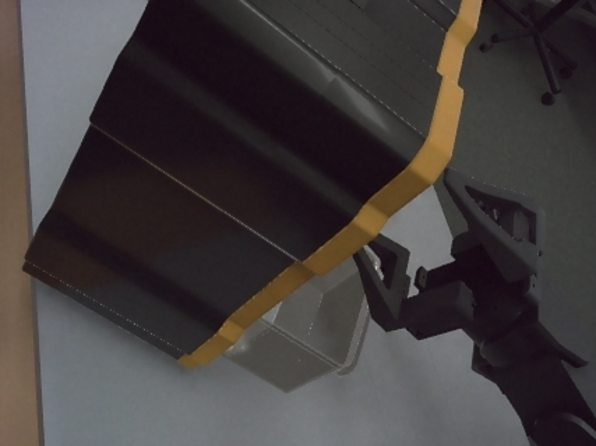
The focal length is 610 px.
**how far away is the spot at (x=91, y=337) from the camera in this shot
Use a full sentence.**
The camera's distance to the spot at (x=91, y=337) comes out to 478 mm.

**In this picture, how far from the camera is the spot at (x=17, y=396)? Use a full sentence.**
The z-distance from the camera to the spot at (x=17, y=396) is 450 mm.

**Is the spot at (x=260, y=223) or the spot at (x=536, y=257) the nearer one? Use a full sentence.**
Looking at the spot at (x=260, y=223) and the spot at (x=536, y=257), the camera sits closer to the spot at (x=260, y=223).

